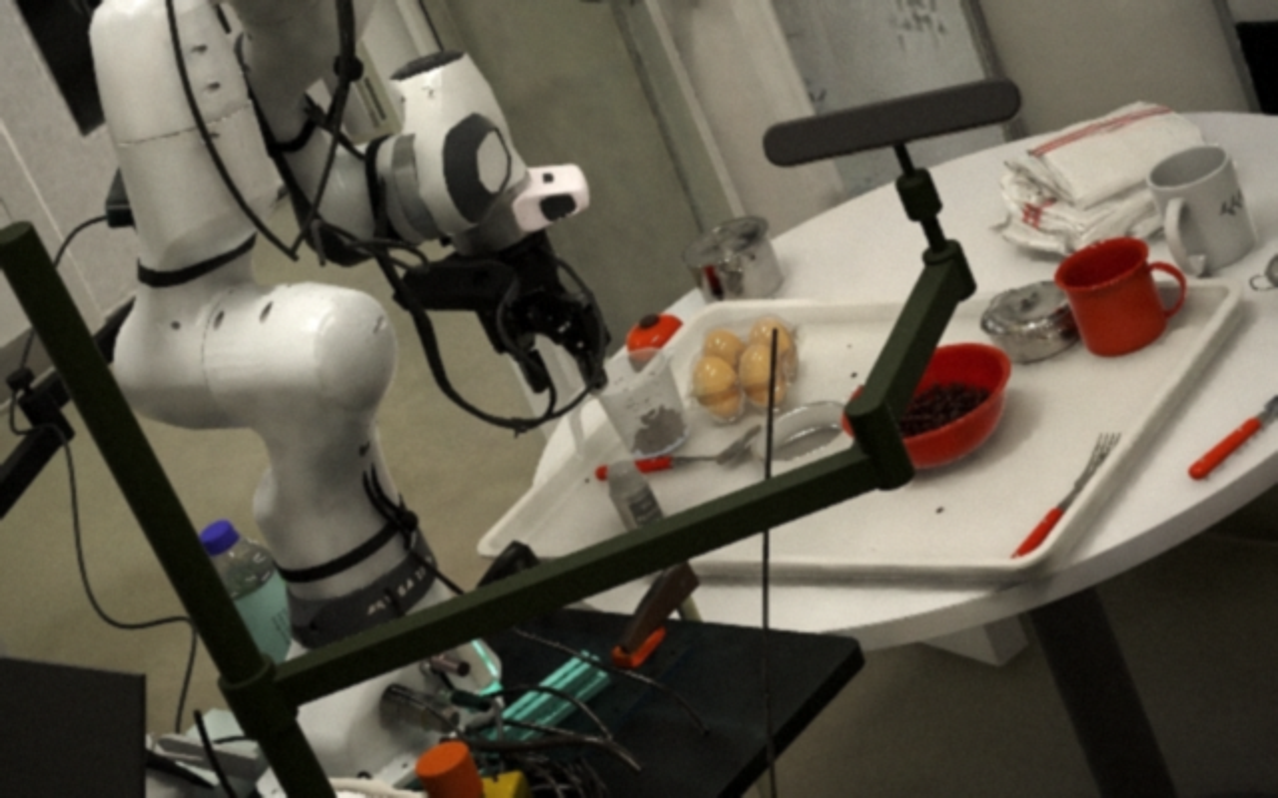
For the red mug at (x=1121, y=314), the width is 0.3 feet.
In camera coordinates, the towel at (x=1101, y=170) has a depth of 10.7 feet.
